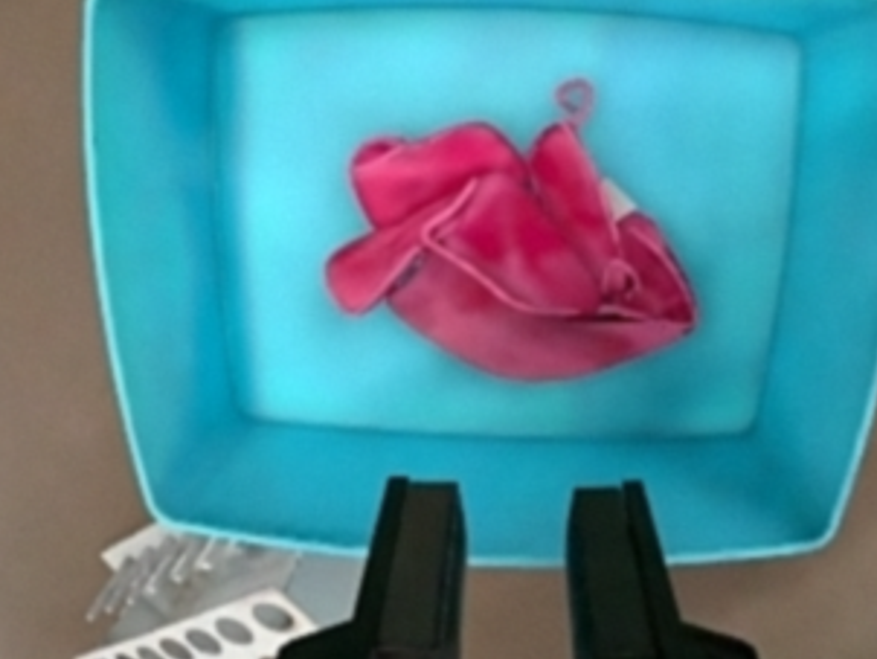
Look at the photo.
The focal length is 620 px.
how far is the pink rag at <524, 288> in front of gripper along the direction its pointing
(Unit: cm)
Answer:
15.5
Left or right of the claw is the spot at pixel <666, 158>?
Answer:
right
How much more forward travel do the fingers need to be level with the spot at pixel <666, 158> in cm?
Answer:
18.7
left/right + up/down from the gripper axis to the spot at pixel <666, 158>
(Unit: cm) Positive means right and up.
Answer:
7.4, 5.0
